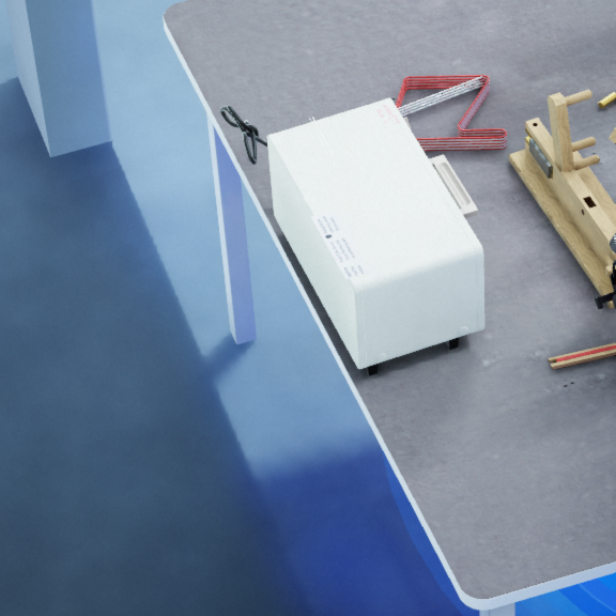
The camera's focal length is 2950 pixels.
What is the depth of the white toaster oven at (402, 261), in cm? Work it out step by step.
True span ≈ 39.8 cm
Endpoints: (324, 118), (451, 349)
Apparent span = √((451 - 324)² + (349 - 118)²) = 264 px
Depth = focal length · true span / apparent span = 2950 · 39.8 / 264 = 444.7 cm
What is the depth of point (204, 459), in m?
5.258
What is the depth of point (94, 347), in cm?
546.9
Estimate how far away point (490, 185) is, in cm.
459.4
